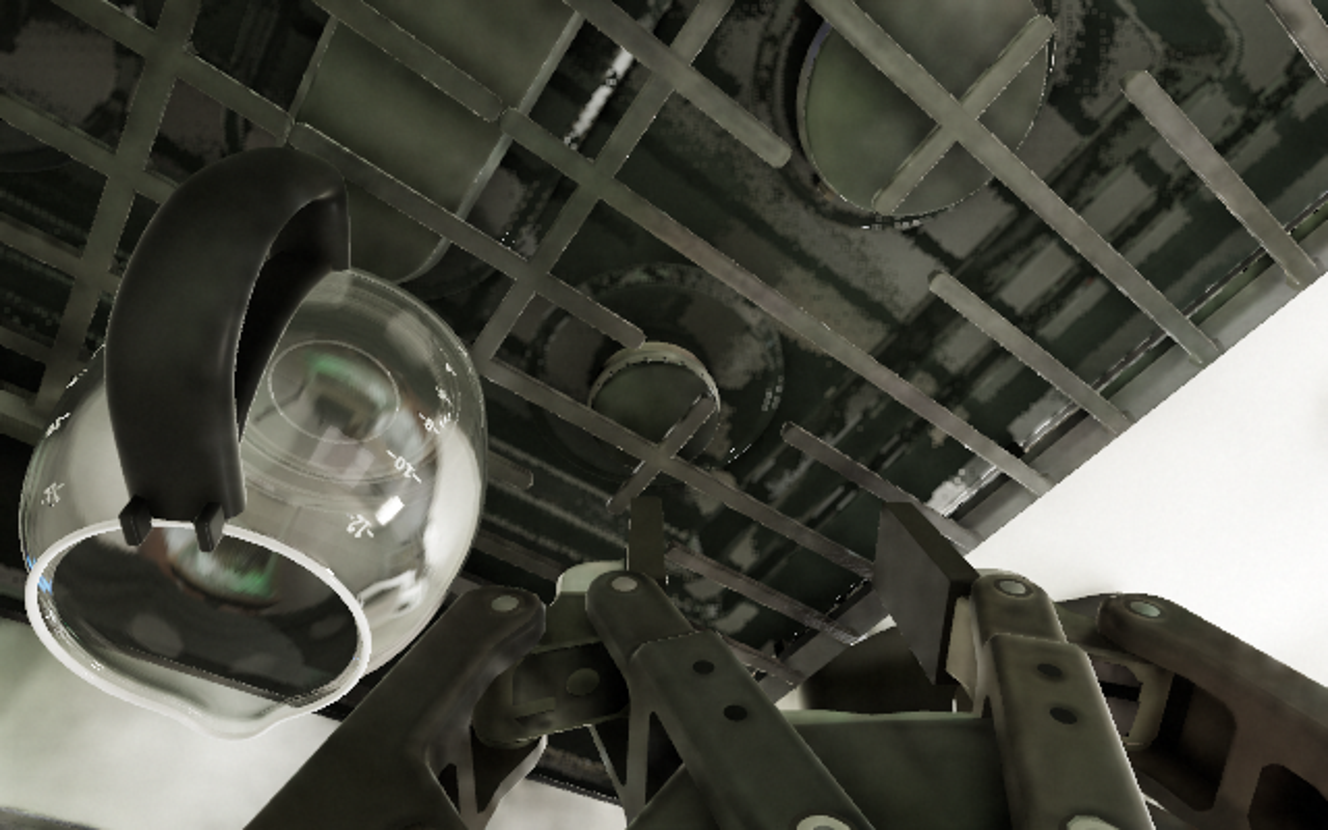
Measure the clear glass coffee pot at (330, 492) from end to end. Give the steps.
Actual size ≈ 16.9 cm
Opposite edges: (146, 707), (368, 271)
Apparent size = √((368 - 146)² + (707 - 271)²) = 489 px
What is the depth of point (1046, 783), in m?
0.07
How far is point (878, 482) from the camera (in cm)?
39.8
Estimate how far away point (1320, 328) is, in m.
0.40
